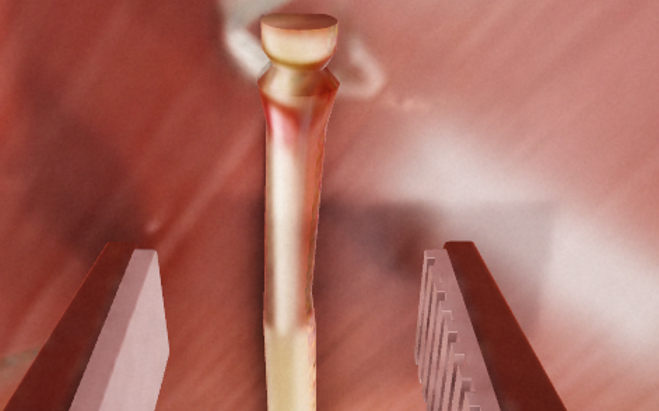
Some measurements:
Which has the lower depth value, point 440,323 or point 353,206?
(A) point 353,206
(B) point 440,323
(B)
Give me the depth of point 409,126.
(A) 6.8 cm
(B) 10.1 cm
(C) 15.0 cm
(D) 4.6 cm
(B)
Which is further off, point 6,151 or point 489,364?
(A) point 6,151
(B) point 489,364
(A)
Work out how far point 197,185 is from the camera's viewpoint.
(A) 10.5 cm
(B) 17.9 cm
(A)
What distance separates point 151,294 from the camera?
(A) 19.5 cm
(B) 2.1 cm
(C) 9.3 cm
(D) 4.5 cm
(C)
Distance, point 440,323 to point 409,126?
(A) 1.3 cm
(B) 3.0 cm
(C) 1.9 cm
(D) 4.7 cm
(B)
